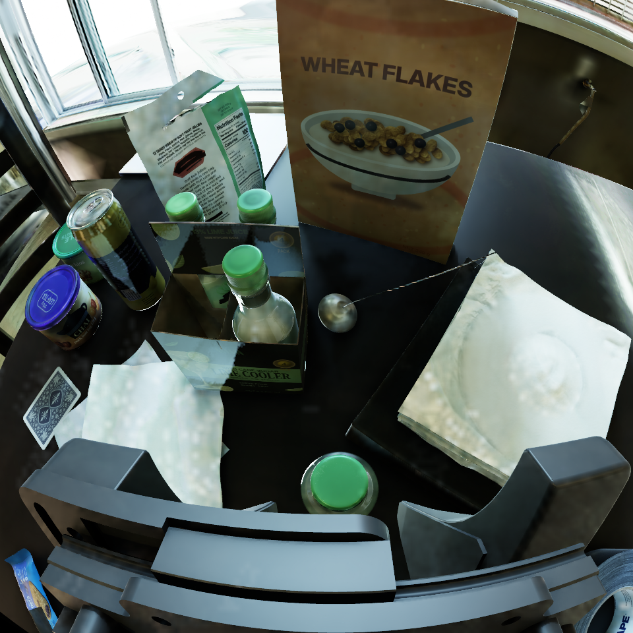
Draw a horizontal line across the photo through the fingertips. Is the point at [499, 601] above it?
No.
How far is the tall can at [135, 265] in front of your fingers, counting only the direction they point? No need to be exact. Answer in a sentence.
Moving straight along its axis, the tool tip reaches the level of the tall can at [135, 265] after 21cm.
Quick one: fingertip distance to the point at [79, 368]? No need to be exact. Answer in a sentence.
The point at [79, 368] is located 36cm from the end effector's fingertips.
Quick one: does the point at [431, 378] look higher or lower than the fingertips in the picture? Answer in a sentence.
In the picture, the point at [431, 378] appears higher than the fingertips.
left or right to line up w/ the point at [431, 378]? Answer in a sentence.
Relative to my fingers, the point at [431, 378] is on my right.
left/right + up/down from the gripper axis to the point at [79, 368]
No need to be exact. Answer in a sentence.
In the gripper's own frame, pointing the fingers straight at the point at [79, 368] calls for a shift of 31cm to the left and 3cm down.
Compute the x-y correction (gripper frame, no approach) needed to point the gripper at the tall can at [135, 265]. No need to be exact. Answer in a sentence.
To line the gripper up with the tall can at [135, 265] in its own frame, it should move 21cm to the left and 8cm up.
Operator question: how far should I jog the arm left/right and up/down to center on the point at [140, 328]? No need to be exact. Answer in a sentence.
To aim the arm at the point at [140, 328], jog it 23cm to the left and 0cm up.
